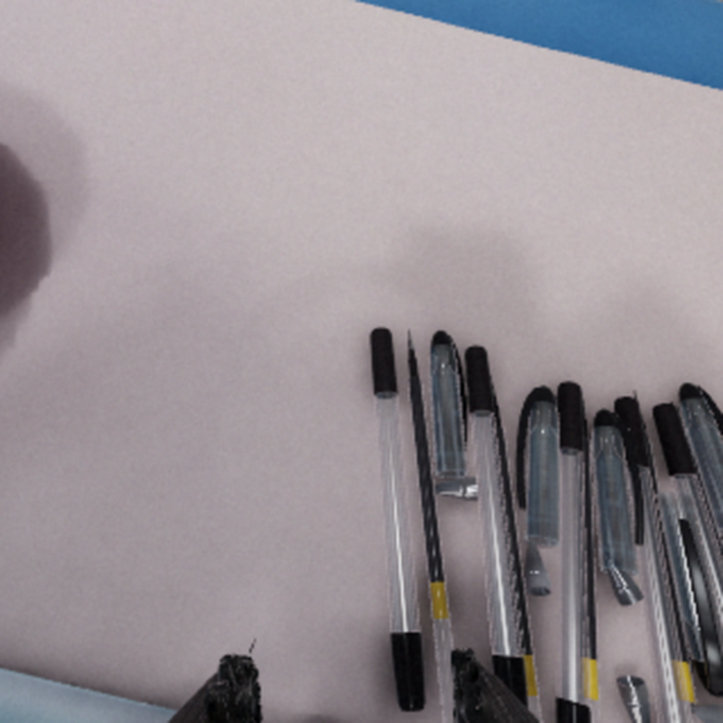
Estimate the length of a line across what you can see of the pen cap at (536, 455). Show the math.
Real size ≈ 5.7 cm
Edge pixels: (535, 387), (539, 543)
Size in pixels = sqrt((539 - 535)^2 + (543 - 387)^2) = 156 px
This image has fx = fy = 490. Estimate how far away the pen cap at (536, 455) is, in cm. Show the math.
Distance from the camera = focal length * real size / size in pixels = 490 * 5.7 / 156 = 17.9 cm
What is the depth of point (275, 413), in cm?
19.0
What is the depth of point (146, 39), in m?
0.307
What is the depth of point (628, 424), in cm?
19.6
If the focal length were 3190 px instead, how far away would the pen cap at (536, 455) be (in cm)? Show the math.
Distance from the camera = focal length * real size / size in pixels = 3190 * 5.7 / 156 = 116.6 cm
